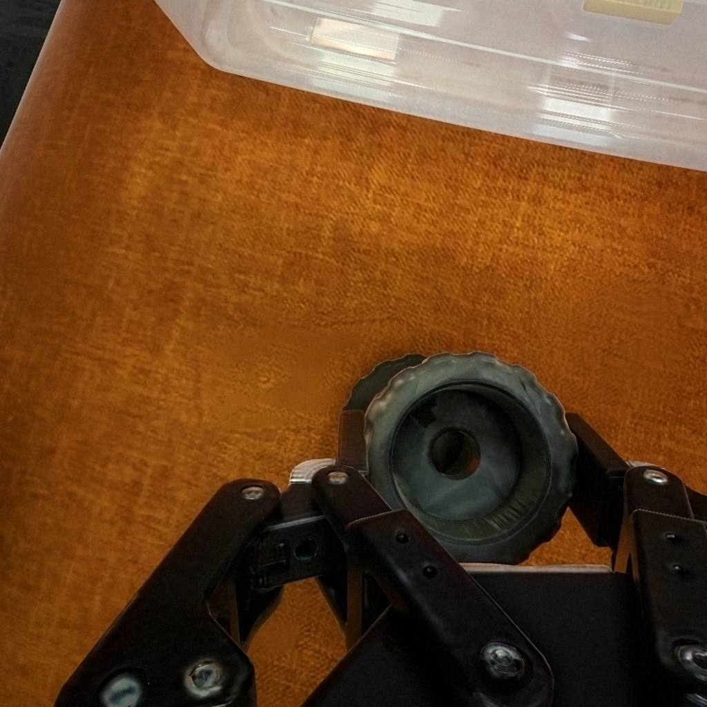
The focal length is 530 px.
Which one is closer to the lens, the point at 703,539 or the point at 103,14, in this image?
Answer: point at 703,539
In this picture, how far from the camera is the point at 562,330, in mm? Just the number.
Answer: 228
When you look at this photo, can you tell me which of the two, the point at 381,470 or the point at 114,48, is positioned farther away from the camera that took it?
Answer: point at 114,48
